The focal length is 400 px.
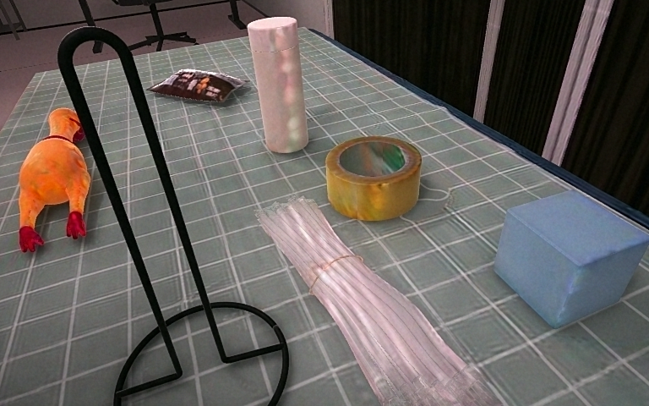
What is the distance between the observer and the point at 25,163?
0.480 meters

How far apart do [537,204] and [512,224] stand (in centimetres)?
2.7

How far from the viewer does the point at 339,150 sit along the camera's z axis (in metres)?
0.465

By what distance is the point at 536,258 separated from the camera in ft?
1.015

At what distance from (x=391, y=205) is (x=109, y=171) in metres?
0.295

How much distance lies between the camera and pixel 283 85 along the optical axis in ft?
1.673

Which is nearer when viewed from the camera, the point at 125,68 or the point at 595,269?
the point at 125,68

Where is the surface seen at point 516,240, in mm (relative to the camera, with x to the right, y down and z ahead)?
(154, 30, 324)

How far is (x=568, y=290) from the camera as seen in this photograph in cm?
28.8

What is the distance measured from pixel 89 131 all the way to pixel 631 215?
18.99 inches

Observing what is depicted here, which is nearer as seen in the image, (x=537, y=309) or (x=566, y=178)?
(x=537, y=309)

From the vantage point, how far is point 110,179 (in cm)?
18.2

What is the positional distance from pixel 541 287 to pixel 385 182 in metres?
0.166

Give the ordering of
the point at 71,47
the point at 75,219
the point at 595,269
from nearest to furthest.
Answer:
the point at 71,47
the point at 595,269
the point at 75,219

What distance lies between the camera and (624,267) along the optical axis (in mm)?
298

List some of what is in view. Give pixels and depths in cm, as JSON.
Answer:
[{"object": "yellow tape roll", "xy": [353, 181], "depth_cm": 41.3}, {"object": "rubber chicken", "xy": [49, 160], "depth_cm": 47.7}, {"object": "white bottle", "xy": [278, 88], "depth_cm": 51.1}, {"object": "snack bag", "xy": [182, 84], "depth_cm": 75.6}, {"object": "blue block", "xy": [536, 248], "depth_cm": 30.6}, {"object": "black toilet paper holder", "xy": [103, 166], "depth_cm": 17.6}]

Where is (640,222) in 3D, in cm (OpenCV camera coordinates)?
(31.7, 1.9, 40.6)

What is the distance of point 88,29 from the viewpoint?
0.147 metres
